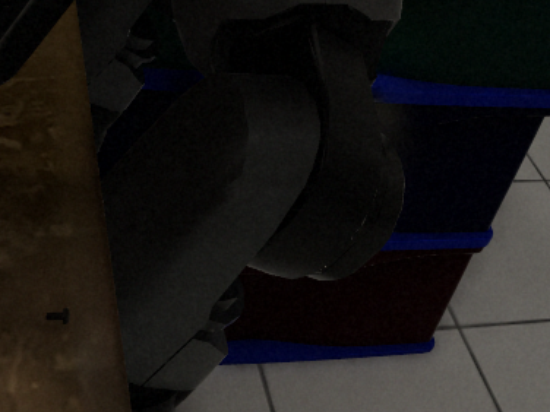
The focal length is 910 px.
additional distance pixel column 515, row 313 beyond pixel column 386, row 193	0.910 m
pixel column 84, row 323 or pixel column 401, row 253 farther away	pixel column 401, row 253
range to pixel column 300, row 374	1.202 m
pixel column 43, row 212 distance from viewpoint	0.244 m
